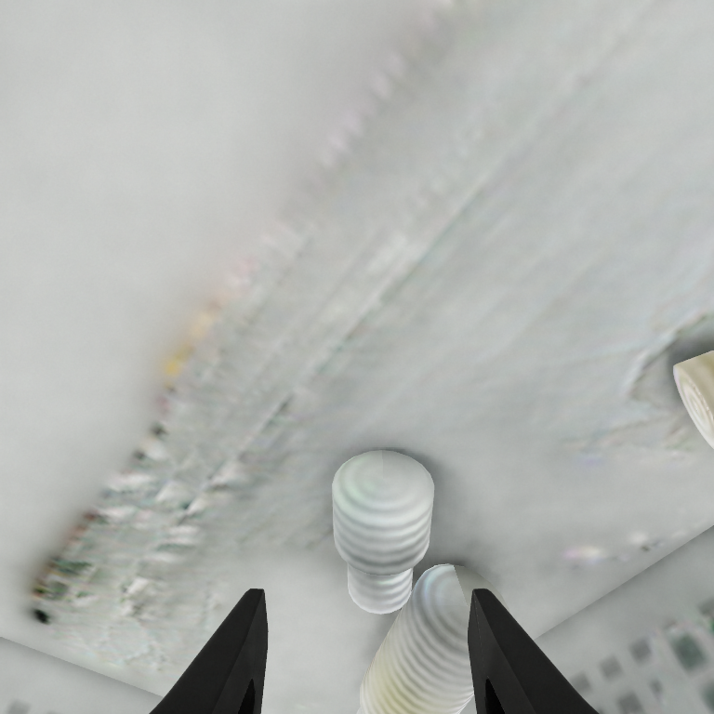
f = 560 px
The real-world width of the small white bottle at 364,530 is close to 23 millimetres.
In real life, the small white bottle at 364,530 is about 43 millimetres long.
